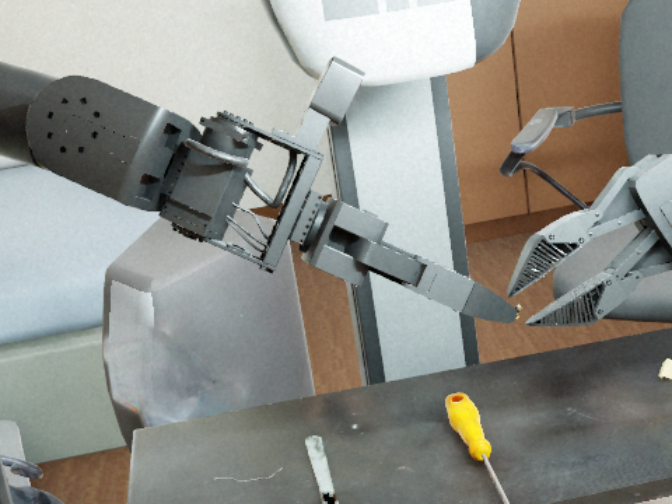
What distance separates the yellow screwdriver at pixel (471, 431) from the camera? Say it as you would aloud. ninety-four centimetres
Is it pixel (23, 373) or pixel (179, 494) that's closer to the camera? pixel (179, 494)
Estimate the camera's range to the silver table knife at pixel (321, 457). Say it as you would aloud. ninety-seven centimetres
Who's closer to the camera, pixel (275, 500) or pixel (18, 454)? pixel (275, 500)
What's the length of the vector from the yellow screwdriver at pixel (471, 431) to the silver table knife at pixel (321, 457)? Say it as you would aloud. thirteen centimetres
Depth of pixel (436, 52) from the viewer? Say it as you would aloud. one hundred eight centimetres
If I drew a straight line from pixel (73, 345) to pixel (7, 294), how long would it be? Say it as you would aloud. eighteen centimetres
